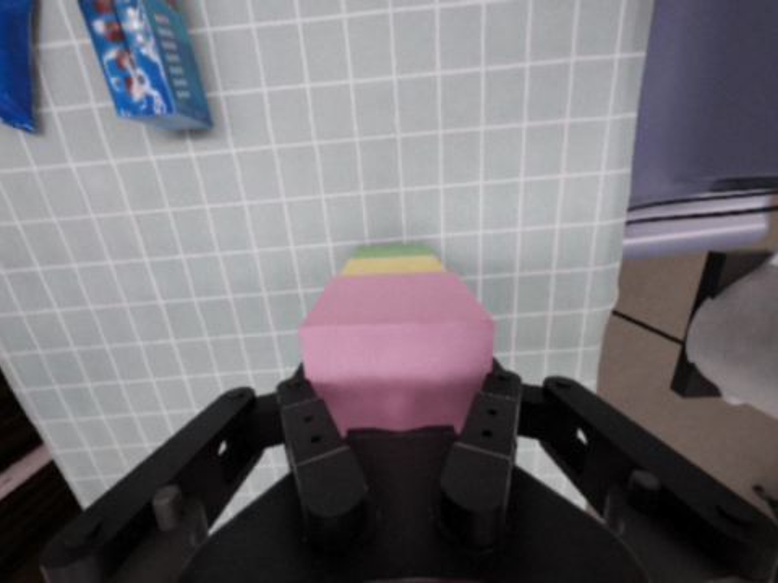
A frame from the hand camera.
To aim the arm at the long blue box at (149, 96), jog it eighteen centimetres left and sixteen centimetres up.
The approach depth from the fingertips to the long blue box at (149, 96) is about eleven centimetres.
